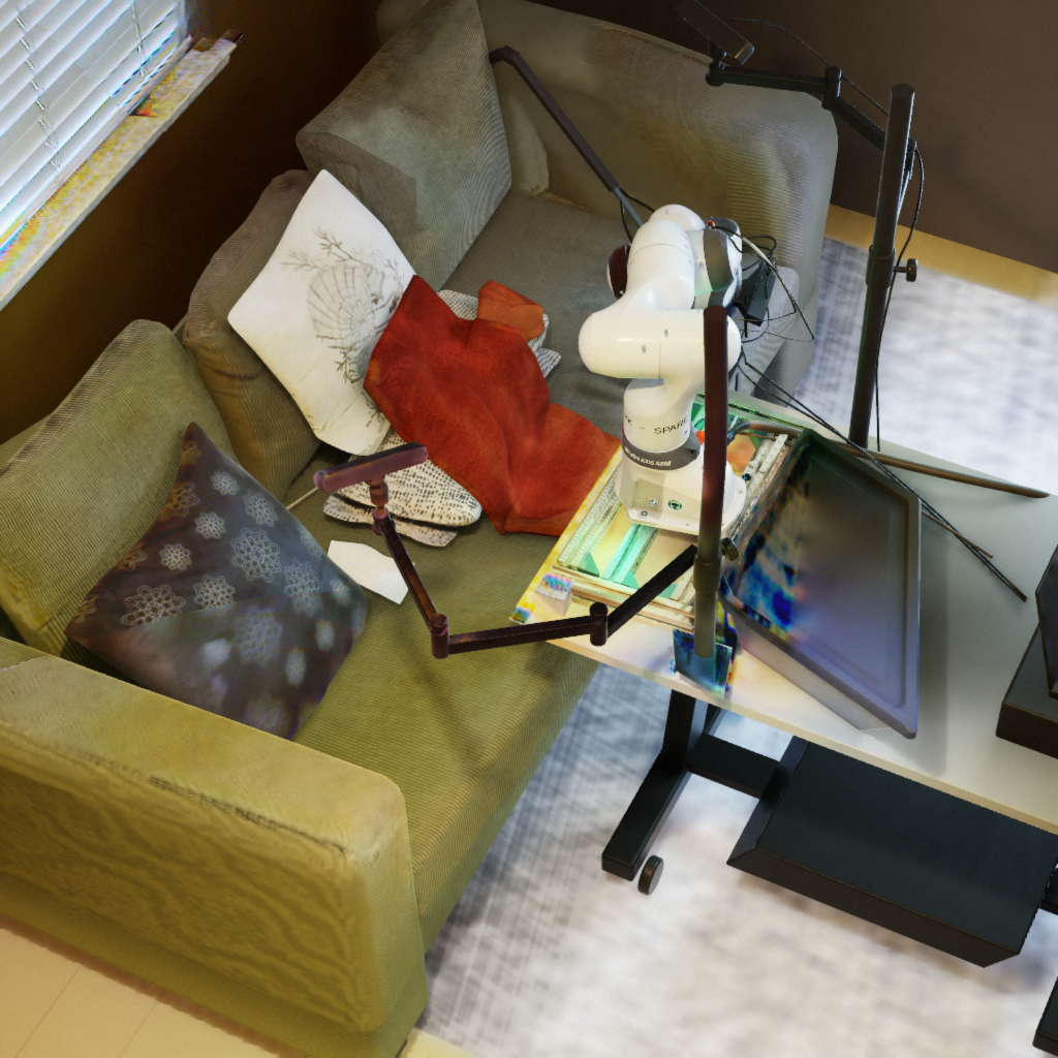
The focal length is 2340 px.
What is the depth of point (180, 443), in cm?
412.1
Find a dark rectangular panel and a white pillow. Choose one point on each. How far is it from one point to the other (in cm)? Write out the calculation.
Dark rectangular panel: pixel (825, 542), depth ~ 370.1 cm
White pillow: pixel (336, 276), depth ~ 427.1 cm
Gap in the image plane ~ 95.4 cm
Depth gap = 427.1 - 370.1 = 57.0 cm
Distance = sqrt(gap in the image plane**2 + depth gap**2) = sqrt(95.4**2 + 57.0**2) = 111.1 cm
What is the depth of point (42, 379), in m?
4.437
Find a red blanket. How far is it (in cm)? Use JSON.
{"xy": [425, 372], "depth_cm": 436.8}
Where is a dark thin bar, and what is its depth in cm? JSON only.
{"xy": [511, 57], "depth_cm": 474.7}
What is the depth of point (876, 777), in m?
4.294
